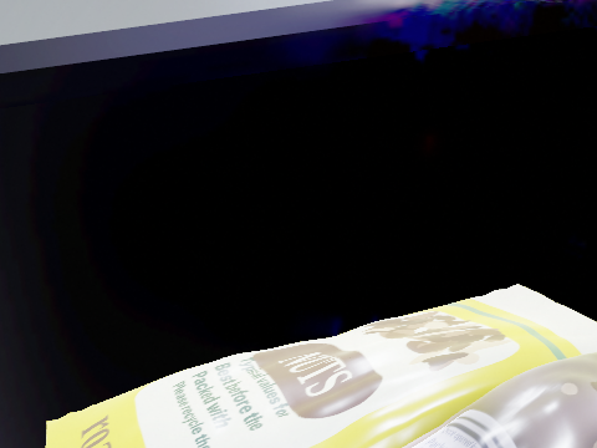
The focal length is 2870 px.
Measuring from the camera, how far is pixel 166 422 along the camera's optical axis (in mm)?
545

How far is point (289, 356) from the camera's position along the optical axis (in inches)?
22.08

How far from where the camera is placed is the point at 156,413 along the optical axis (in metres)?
0.55

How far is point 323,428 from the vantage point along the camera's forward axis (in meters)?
0.52

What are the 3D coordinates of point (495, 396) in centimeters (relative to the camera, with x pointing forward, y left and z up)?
(51.3, -3.5, -3.1)

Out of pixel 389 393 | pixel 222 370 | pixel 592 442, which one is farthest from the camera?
pixel 222 370

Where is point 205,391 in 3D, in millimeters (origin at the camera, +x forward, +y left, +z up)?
(554, 18, -32)

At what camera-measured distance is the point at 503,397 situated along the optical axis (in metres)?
0.51

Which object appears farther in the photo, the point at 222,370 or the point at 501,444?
the point at 222,370

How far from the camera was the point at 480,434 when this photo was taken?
0.50m

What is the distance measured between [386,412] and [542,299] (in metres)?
0.07

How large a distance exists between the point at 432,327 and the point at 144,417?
5.9 cm

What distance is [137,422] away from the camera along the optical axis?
552 mm

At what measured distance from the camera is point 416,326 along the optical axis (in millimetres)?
563

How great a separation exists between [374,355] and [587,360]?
0.04 metres

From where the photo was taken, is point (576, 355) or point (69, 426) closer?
point (576, 355)

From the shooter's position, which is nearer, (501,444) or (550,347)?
(501,444)

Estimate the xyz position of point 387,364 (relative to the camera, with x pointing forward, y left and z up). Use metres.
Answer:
(0.539, -0.017, -0.026)

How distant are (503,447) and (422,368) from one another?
4.0 cm

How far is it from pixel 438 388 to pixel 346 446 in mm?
21

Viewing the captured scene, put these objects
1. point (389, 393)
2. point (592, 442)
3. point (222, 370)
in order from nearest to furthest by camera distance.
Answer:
point (592, 442) < point (389, 393) < point (222, 370)

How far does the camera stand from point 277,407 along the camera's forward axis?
1.760 feet

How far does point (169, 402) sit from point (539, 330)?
0.239ft
